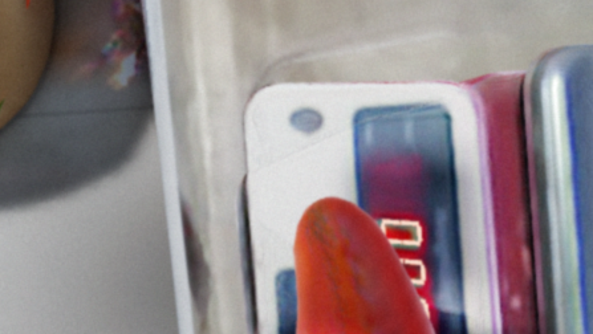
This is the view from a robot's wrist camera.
which one is more distant pixel column 402, row 166 or pixel column 329, row 219
A: pixel column 329, row 219
B: pixel column 402, row 166
B
Next, the distance between pixel column 468, row 333 and pixel column 431, row 188.
A: 3.5 inches
B: 1.1 inches
C: 1.9 inches
D: 6.4 inches
C
What depth would a depth sensor at the camera report for pixel column 409, row 256?
A: 7.3 inches
B: 3.7 inches
C: 14.2 inches
D: 27.7 inches
A
Can you estimate how far pixel column 402, row 166 is from pixel column 329, row 219?
A: 3.1 inches
B: 1.1 inches
C: 1.8 inches
A
Determine whether pixel column 399, row 278 is positioned farther from the camera than pixel column 463, row 110.
A: No
B: Yes
A
From where this photo was taken, how far away is pixel column 468, row 333?
A: 3.2 inches
B: 7.0 inches
C: 15.1 inches
D: 32.7 inches
B
How far off is pixel column 463, row 110 from pixel column 409, row 256?
A: 1.2 inches
B: 0.7 inches
C: 0.4 inches
D: 2.1 inches
D
